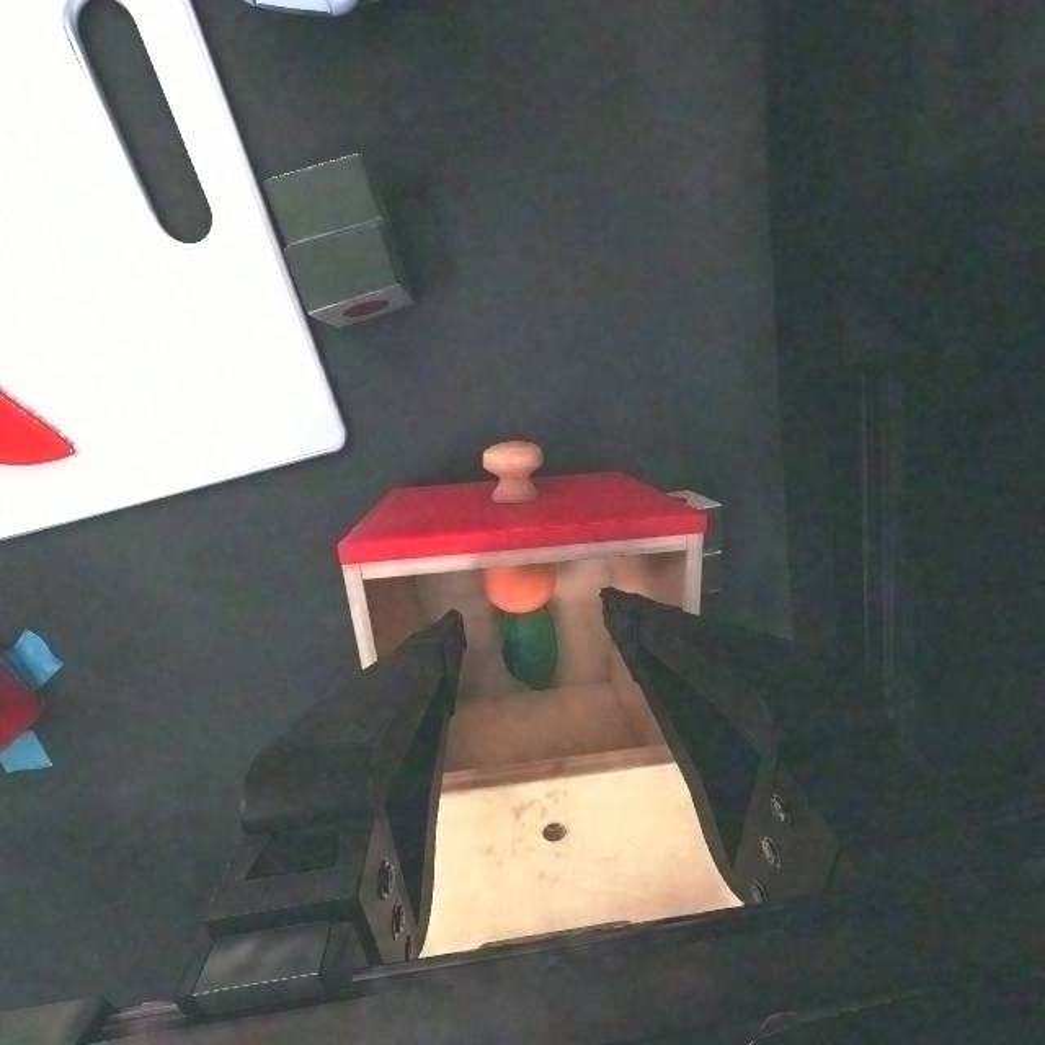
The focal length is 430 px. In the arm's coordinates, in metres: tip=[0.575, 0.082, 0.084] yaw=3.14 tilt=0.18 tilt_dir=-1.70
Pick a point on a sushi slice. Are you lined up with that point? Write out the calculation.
Sushi slice: at (315, 191)
Spot straight below the gripper: (521, 566)
Error right in the picture ≈ -0.059 m
Error up in the picture ≈ 0.144 m
Picture right, in the arm's axes = (cos(yaw), sin(yaw)) = (cos(3.14), sin(3.14)) = (-1.000, 0.002)
Picture up, in the arm's axes = (-sin(yaw), cos(yaw)) = (-0.002, -1.000)
Move = error right × picture right + error up × picture up = -0.059 × (-1.000, 0.002) + 0.144 × (-0.002, -1.000) = (0.059, -0.144) m
New position = tip + move = (0.575, 0.082) + (0.059, -0.144) = (0.634, -0.062) m
Length of the move = √(0.059² + (-0.144)²) = 0.156 m
Lined up (within 0.02 m)? 0.156 ≥ 0.02, so no
